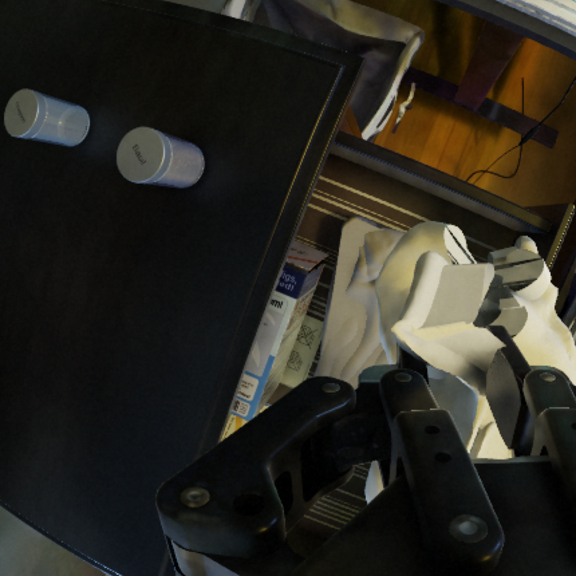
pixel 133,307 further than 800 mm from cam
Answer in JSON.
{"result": false}
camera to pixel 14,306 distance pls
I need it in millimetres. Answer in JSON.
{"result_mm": 528}
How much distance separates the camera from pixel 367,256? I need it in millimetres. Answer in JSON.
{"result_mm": 579}
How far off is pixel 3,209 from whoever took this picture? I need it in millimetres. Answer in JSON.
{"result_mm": 516}
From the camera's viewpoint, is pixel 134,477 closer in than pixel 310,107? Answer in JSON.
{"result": false}
